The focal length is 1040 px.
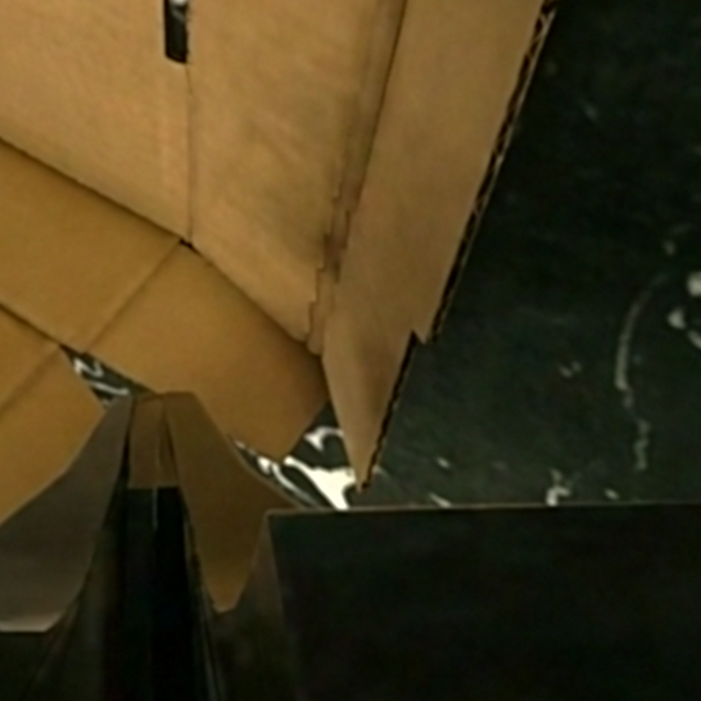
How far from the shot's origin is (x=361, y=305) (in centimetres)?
15.3

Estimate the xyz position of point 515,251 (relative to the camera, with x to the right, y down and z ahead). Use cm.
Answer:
(2.3, -1.4, 15.5)

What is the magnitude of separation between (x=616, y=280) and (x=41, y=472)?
9.0 cm

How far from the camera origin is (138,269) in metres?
0.187

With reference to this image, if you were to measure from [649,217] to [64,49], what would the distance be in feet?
0.318

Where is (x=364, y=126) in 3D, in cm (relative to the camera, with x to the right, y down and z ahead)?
(0.2, -3.0, 14.2)

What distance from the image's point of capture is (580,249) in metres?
0.149

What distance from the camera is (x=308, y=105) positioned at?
0.483ft

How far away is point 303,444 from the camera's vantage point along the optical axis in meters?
0.225

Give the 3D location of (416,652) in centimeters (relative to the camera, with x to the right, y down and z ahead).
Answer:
(0.2, 1.0, 3.5)

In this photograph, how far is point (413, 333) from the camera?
5.26 inches

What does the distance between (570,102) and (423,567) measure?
0.106m

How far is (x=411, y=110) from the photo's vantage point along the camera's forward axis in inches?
4.99

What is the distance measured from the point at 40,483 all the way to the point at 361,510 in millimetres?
133

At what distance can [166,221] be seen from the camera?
19.0 centimetres

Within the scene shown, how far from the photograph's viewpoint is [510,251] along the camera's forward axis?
155mm
